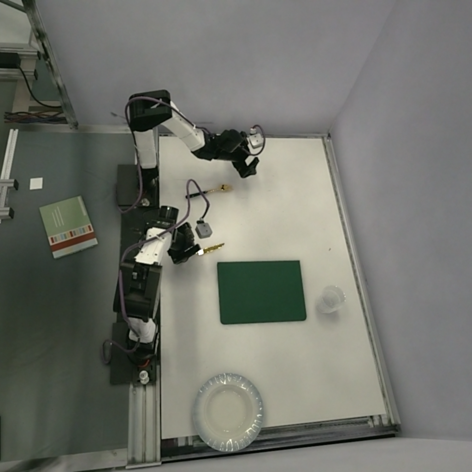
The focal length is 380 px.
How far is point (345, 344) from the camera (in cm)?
129.3
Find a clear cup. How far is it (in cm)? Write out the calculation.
Location: (334, 301)
Edge pixels: (320, 293), (341, 307)
Size in the image = sqrt((341 - 320)^2 + (307 - 293)^2) = 25 px
Real size ≈ 8.2 cm
Distance from the camera = focal length * real size / size in the image = 380 * 8.2 / 25 = 124.6 cm
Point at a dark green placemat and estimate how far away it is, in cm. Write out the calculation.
Location: (241, 297)
Edge pixels: (218, 293), (303, 289)
Size in the image = sqrt((303 - 218)^2 + (293 - 289)^2) = 85 px
Real size ≈ 30.0 cm
Distance from the camera = focal length * real size / size in the image = 380 * 30.0 / 85 = 134.1 cm
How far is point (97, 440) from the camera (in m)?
1.078
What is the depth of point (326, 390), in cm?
122.0
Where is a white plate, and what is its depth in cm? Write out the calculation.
Location: (235, 410)
Edge pixels: (192, 412), (264, 412)
Size in the image = 264 - 192 = 72 px
Real size ≈ 21.0 cm
Distance from the camera = focal length * real size / size in the image = 380 * 21.0 / 72 = 110.8 cm
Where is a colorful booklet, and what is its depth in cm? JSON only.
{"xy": [71, 214], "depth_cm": 135.5}
